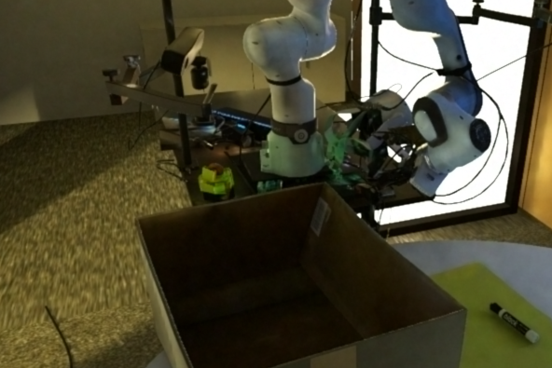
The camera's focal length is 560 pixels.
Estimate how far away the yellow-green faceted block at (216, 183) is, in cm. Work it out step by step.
Physical size ≈ 9.2 cm
Edge pixels: (216, 164), (216, 201)
Apparent size = 201 - 164 = 37 px
Distance = focal length × physical size / apparent size = 560 × 9.2 / 37 = 139.2 cm
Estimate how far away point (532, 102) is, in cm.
280.5
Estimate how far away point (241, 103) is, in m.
2.16
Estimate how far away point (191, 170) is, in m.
1.58
